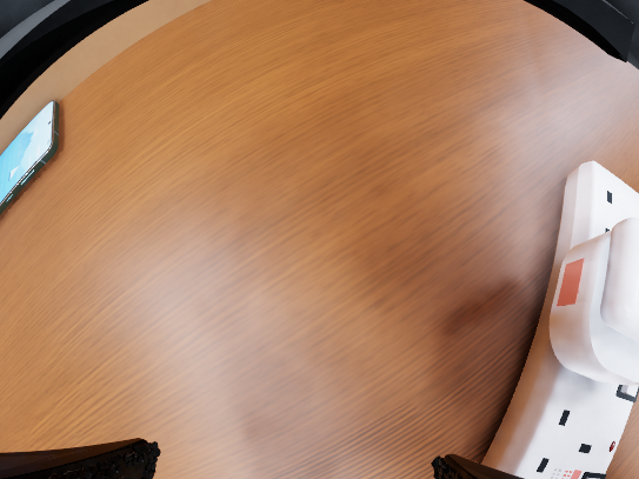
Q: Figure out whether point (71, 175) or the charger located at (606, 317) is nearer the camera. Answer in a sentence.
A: Pretty sure it's the charger located at (606, 317).
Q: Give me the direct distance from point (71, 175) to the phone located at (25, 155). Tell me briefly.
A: 0.071 metres
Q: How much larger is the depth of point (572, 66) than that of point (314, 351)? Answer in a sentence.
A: My estimate is 0.038 metres.
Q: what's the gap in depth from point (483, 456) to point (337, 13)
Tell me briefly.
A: About 0.079 metres.
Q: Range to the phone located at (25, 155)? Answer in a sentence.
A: I'd say 0.169 metres.
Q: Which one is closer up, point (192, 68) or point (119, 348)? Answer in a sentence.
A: Point (119, 348) is the nearer one.
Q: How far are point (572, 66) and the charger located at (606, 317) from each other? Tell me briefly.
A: Roughly 0.222 metres in a straight line.
